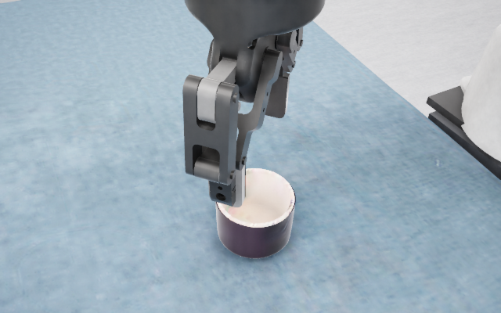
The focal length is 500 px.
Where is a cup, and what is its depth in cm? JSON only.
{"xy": [252, 226], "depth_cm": 34.6}
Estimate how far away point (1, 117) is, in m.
0.492
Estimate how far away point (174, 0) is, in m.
0.698
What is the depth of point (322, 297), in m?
0.353
